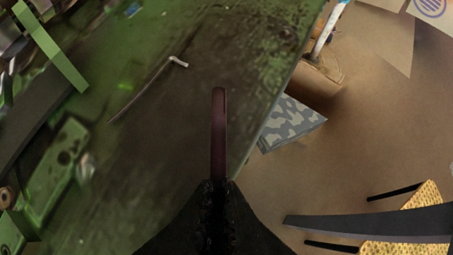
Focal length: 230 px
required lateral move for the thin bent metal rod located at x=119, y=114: left
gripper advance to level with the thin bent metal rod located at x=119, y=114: 7 cm
